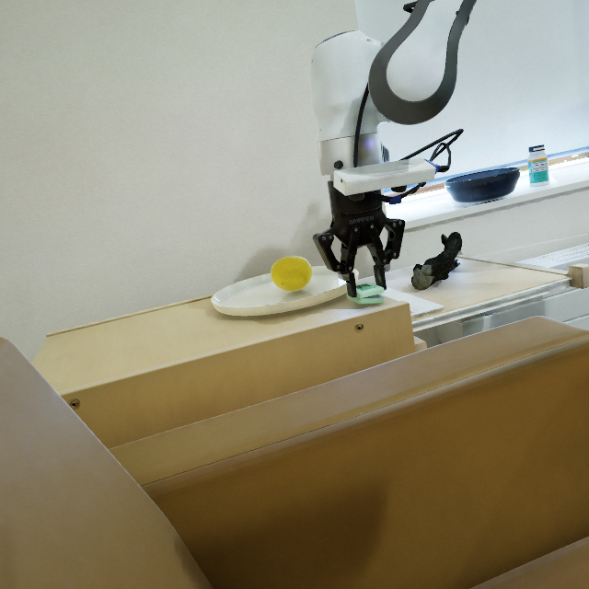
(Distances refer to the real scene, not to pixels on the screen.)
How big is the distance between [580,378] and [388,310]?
0.824ft

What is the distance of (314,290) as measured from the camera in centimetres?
93.1

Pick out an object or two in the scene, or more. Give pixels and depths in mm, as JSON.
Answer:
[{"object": "blue bowl", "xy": [459, 190], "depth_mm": 1338}, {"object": "mint-green rounded block", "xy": [367, 291], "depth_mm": 787}, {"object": "black sock", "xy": [432, 265], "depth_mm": 937}]

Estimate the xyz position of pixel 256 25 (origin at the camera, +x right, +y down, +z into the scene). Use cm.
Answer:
(-7.9, -55.8, 111.4)

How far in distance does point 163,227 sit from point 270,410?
0.637m

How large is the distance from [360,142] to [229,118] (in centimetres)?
49.8

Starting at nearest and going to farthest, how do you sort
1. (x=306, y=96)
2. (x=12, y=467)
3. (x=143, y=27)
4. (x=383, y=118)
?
(x=12, y=467) → (x=383, y=118) → (x=143, y=27) → (x=306, y=96)

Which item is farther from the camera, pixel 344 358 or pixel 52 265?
pixel 52 265

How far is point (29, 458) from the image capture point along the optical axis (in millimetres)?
343

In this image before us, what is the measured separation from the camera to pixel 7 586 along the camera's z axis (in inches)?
9.82

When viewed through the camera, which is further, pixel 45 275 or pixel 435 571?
pixel 45 275

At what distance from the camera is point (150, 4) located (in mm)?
1050

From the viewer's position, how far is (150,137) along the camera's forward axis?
1.089 metres

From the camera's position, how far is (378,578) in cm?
59.4

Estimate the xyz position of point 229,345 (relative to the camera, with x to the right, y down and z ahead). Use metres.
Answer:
(-0.088, 0.070, 0.732)

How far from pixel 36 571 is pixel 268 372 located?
457 mm

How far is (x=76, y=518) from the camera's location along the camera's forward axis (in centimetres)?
34.9

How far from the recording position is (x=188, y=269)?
1.152 m
